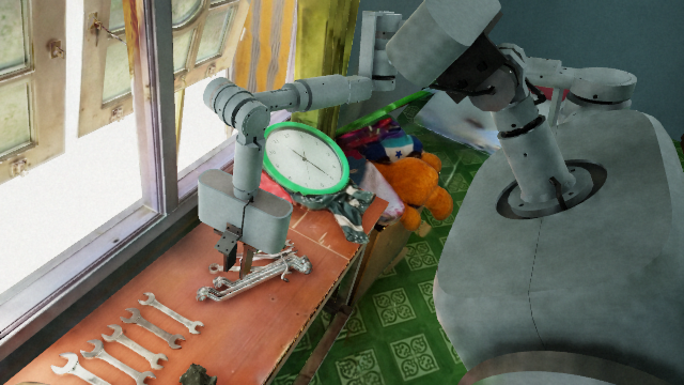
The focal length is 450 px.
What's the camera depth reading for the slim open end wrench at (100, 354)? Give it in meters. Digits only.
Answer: 0.794
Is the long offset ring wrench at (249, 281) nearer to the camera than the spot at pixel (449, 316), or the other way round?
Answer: spot at pixel (449, 316)
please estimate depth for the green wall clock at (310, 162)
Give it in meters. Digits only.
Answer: 1.285
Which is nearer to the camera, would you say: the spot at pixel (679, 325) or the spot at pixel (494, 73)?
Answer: spot at pixel (679, 325)
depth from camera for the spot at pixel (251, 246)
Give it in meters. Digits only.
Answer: 0.737
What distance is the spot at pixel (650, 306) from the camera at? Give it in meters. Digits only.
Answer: 0.249
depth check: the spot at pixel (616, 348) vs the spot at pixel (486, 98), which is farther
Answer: spot at pixel (486, 98)
